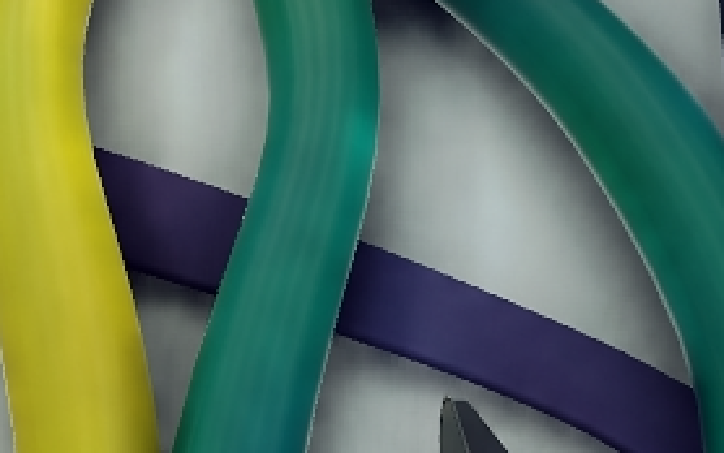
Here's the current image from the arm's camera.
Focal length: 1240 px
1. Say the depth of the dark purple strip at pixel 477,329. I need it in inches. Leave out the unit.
4.2
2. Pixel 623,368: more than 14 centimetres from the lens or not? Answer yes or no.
No
